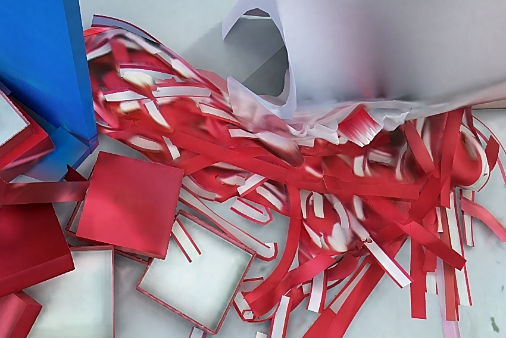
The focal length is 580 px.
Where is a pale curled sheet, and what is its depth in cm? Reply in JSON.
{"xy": [410, 27], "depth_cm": 59.3}
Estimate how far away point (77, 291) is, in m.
0.55
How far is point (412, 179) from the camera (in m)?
0.63
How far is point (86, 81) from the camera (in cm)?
48.6
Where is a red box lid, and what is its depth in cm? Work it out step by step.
Location: (197, 300)
Opposite edges: (175, 312), (221, 231)
Apparent span = sqrt((221 - 175)^2 + (312 - 231)^2) = 93 px
Actual span: about 9.3 cm
Depth = focal length * actual span / apparent span = 580 * 9.3 / 93 = 58.0 cm
